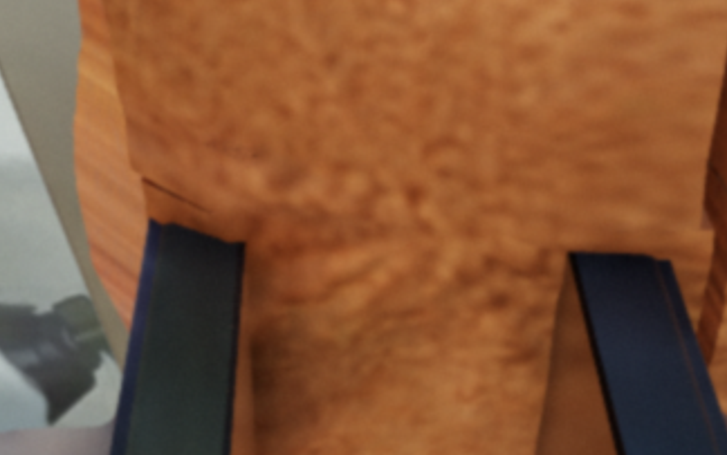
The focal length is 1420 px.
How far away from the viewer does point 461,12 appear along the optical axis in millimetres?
89

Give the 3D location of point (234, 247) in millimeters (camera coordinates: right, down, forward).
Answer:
(-9, 1, 101)

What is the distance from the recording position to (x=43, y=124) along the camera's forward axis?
21.7cm

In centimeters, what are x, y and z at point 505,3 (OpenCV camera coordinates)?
(0.9, -1.4, 8.8)

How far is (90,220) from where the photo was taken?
14.9cm

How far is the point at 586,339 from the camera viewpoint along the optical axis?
93 millimetres

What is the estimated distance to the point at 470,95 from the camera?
9.3 centimetres

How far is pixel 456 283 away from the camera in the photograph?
0.103 m

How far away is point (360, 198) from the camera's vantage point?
0.099m

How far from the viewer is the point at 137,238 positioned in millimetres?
143

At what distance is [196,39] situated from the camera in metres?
0.091

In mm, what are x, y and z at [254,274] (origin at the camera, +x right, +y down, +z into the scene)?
(-8, 3, 103)
